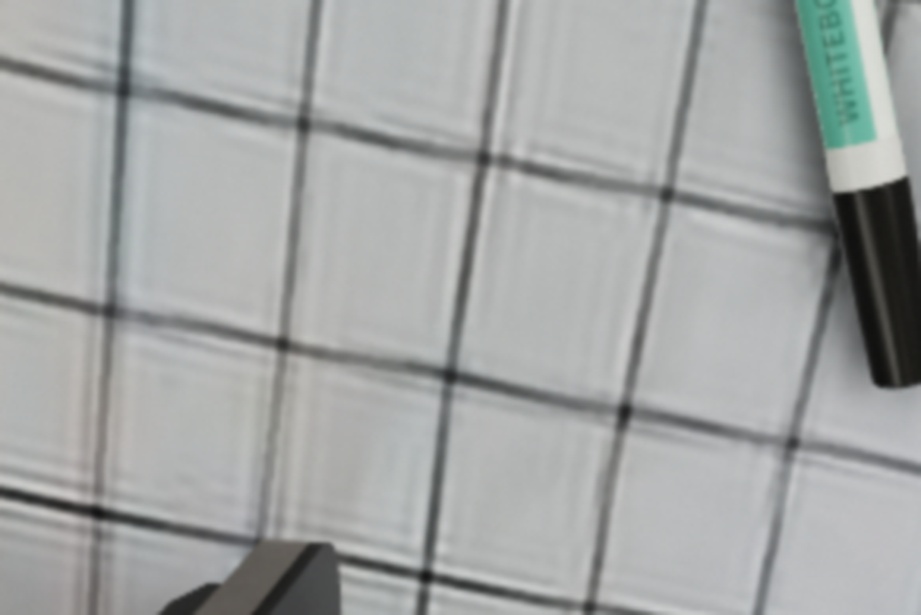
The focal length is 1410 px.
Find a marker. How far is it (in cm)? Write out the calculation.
Position in the image: (850, 36)
Edges: (807, 59), (882, 45)
Size in pixels = √((882 - 807)² + (59 - 45)²) = 76 px
Physical size ≈ 1.4 cm
Distance = focal length · physical size / size in pixels = 1410 · 1.4 / 76 = 26.0 cm
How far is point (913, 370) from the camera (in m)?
0.283
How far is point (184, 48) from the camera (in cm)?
28.6
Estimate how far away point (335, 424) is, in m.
0.310
